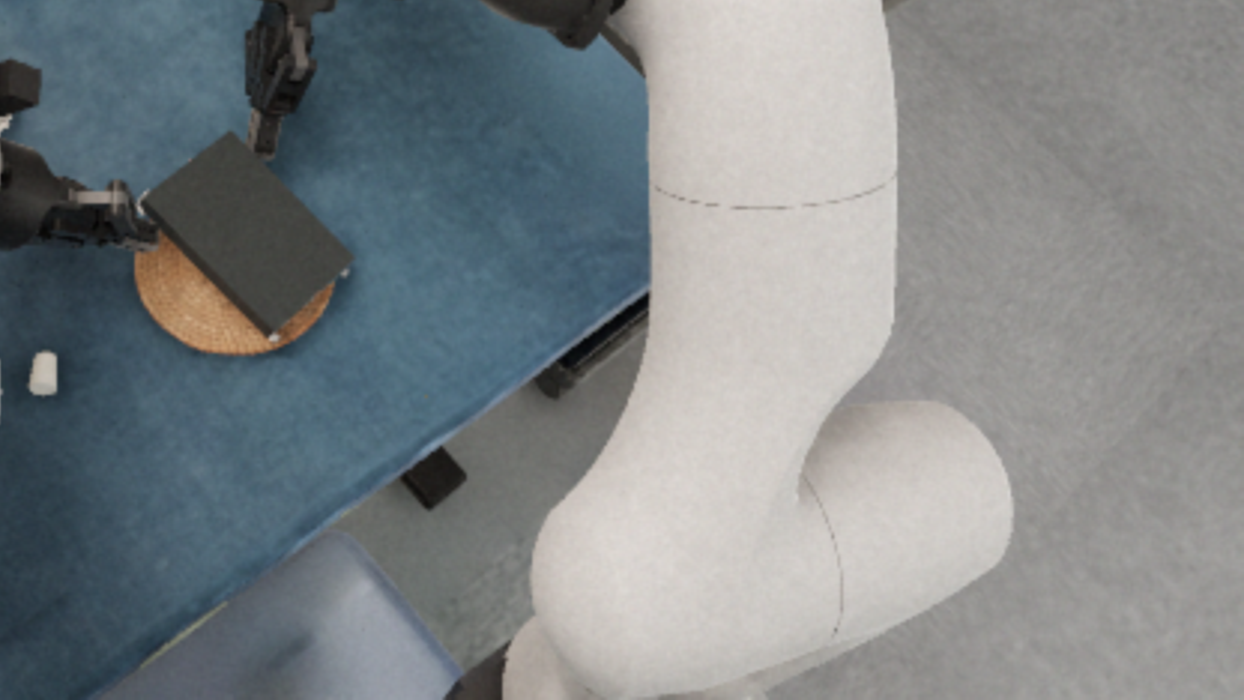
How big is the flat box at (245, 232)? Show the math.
Actual span ≈ 14.4 cm
Edges: (180, 167), (312, 298)
Span in pixels = √((312 − 180)² + (298 − 167)²) = 186 px
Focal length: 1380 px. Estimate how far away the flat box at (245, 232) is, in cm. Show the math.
Depth = focal length × actual span / span in pixels = 1380 × 14.4 / 186 = 106.8 cm
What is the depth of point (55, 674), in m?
0.93
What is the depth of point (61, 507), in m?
0.98
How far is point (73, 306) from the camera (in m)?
1.06
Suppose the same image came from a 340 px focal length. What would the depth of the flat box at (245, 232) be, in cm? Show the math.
Depth = focal length × actual span / span in pixels = 340 × 14.4 / 186 = 26.3 cm
